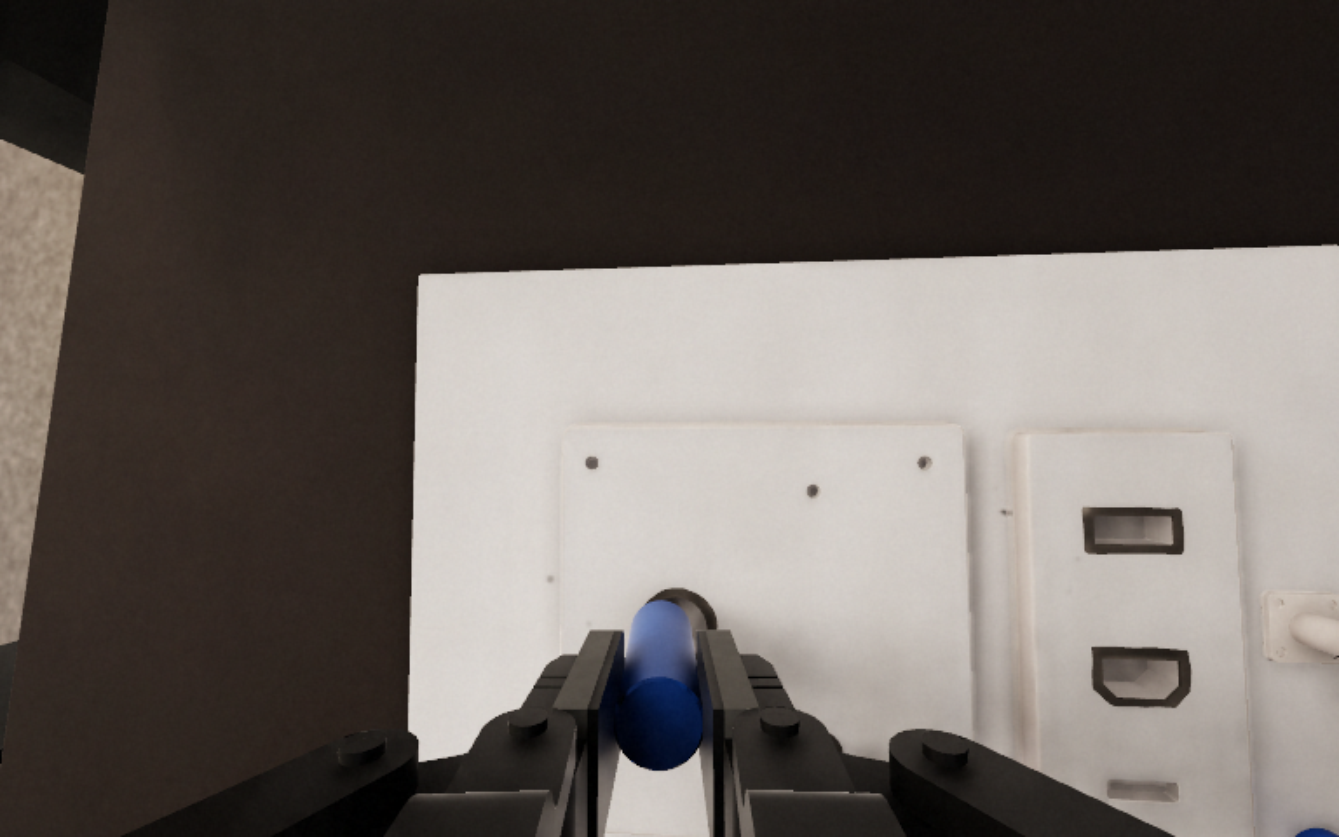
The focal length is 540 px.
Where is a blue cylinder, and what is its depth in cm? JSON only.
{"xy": [666, 658], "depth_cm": 10.4}
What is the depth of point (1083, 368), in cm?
15.0
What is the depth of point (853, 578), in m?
0.145
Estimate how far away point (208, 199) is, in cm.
18.5
